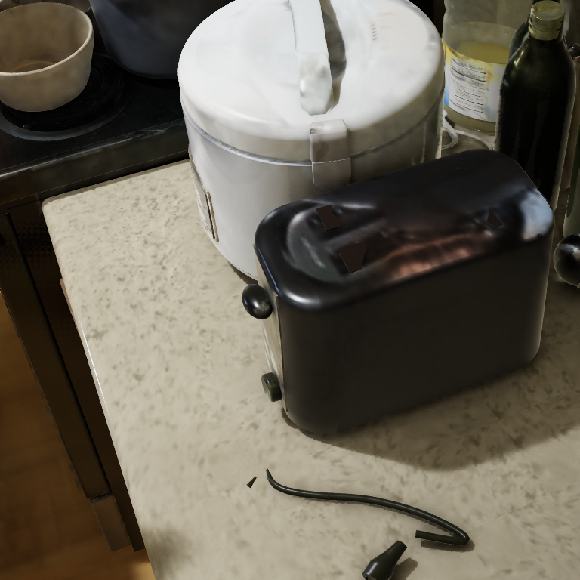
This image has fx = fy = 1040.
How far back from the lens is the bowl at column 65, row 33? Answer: 1329 millimeters
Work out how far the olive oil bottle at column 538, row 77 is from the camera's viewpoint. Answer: 1041 millimeters
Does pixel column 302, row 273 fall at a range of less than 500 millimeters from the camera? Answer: No
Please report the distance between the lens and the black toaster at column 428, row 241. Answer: 895 millimeters
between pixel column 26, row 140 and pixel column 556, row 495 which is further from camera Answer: Pixel column 26, row 140
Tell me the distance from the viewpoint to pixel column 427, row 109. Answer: 992 millimeters
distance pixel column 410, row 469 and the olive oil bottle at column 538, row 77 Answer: 409 millimeters
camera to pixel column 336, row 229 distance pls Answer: 918 millimeters
